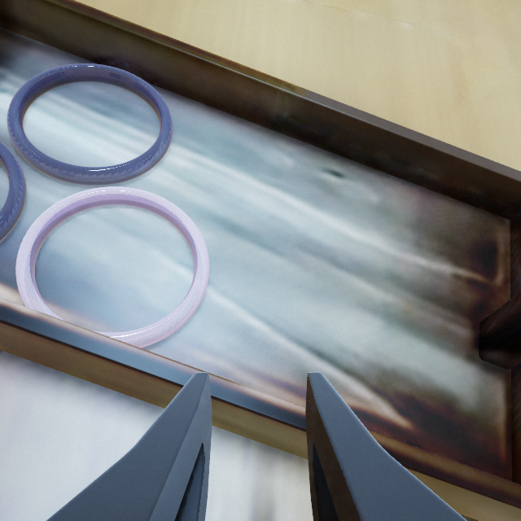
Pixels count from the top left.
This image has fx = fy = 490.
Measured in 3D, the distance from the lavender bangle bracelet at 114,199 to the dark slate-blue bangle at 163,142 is 3.6 centimeters.
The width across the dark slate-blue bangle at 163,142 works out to 6.7 centimeters.
